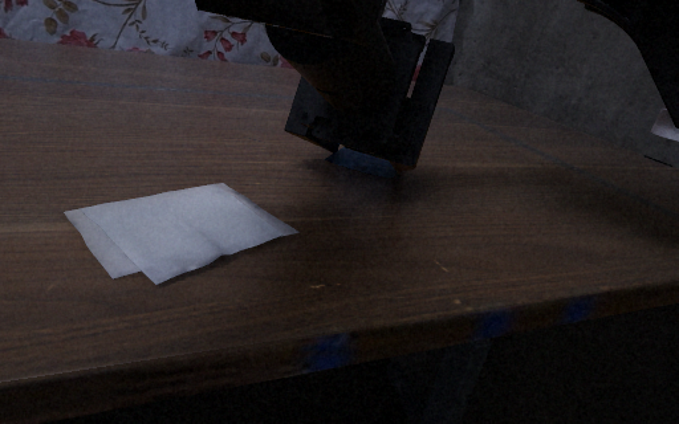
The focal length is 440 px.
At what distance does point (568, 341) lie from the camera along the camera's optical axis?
0.813 meters

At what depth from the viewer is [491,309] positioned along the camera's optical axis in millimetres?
244

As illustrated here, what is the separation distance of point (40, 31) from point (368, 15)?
75.2cm

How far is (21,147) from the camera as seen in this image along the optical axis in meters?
0.331

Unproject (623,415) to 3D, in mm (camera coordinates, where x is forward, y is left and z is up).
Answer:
(720, -469, -335)

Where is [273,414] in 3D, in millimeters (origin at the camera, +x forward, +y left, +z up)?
(1166, 175, -540)

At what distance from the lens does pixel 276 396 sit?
1217 mm

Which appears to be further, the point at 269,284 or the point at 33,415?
the point at 269,284

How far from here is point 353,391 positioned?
4.190ft

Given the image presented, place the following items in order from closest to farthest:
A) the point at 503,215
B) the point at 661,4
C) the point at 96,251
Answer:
1. the point at 96,251
2. the point at 661,4
3. the point at 503,215

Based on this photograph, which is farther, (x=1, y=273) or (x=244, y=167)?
(x=244, y=167)

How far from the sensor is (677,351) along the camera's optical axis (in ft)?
2.122

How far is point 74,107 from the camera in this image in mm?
436

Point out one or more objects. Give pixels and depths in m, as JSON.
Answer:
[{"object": "white tissue", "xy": [109, 229], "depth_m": 0.246}]

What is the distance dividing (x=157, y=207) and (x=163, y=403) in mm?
1057

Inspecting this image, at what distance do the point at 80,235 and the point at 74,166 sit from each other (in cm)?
10.2

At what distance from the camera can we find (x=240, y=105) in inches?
21.73

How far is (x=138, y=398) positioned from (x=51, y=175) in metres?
0.194
